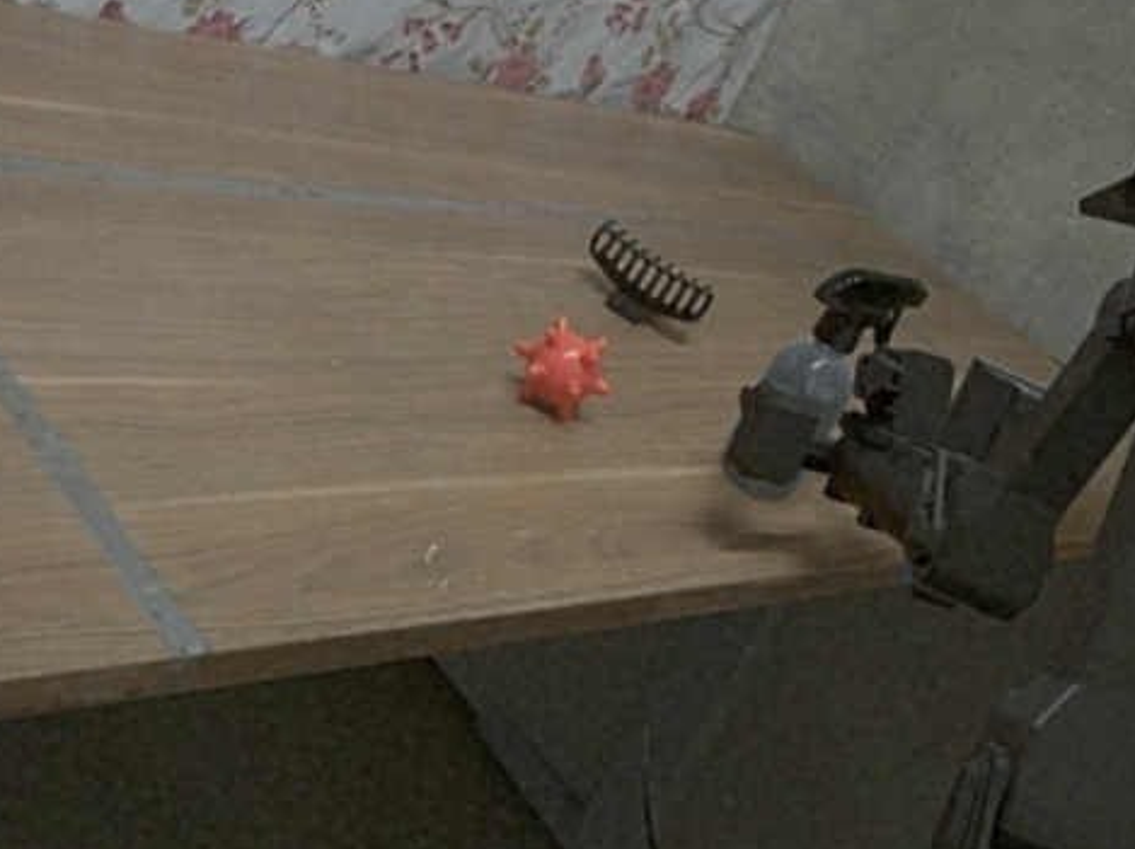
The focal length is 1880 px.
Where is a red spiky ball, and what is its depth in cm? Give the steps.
Pixel: (557, 361)
Endpoints: (559, 317), (565, 420)
Size in the image = √((565 - 559)² + (420 - 317)²) = 103 px
True size ≈ 7.1 cm
Depth = focal length · true size / size in the image = 1880 · 7.1 / 103 = 129.6 cm
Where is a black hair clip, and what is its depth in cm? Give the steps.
Pixel: (637, 301)
Endpoints: (590, 249), (694, 321)
Size in the image = √((694 - 590)² + (321 - 249)²) = 126 px
True size ≈ 10.6 cm
Depth = focal length · true size / size in the image = 1880 · 10.6 / 126 = 158.2 cm
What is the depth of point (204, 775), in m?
2.13
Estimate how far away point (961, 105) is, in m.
2.12
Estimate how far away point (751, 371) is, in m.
1.55
